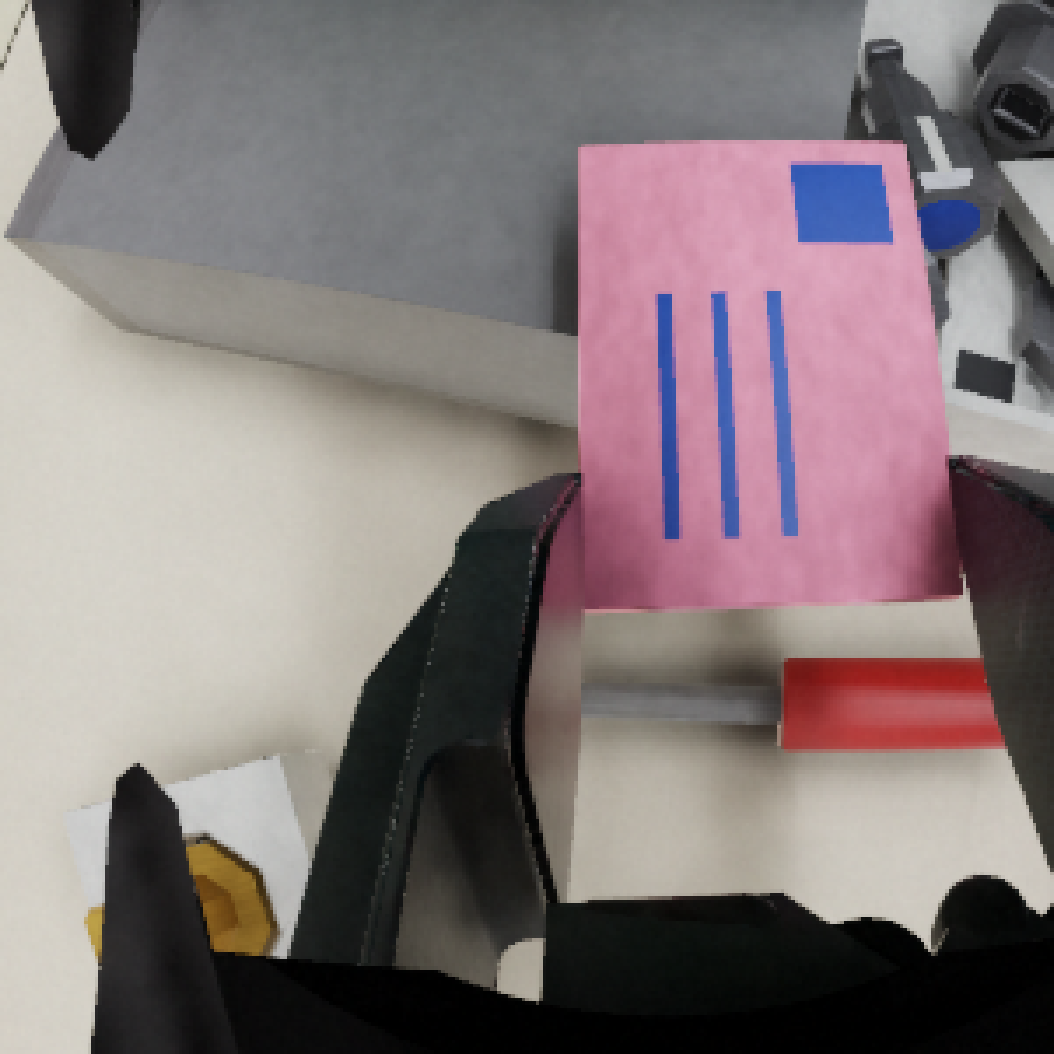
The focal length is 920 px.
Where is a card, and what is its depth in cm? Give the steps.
Position in the image: (789, 484)
Edges: (578, 381), (941, 366)
Span in pixels = √((941 − 578)² + (381 − 366)²) = 363 px
True span ≈ 4.6 cm
Distance from the camera = focal length × true span / span in pixels = 920 × 4.6 / 363 = 11.7 cm
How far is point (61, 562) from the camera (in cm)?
18.4
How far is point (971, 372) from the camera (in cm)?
17.5
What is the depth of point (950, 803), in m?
0.171
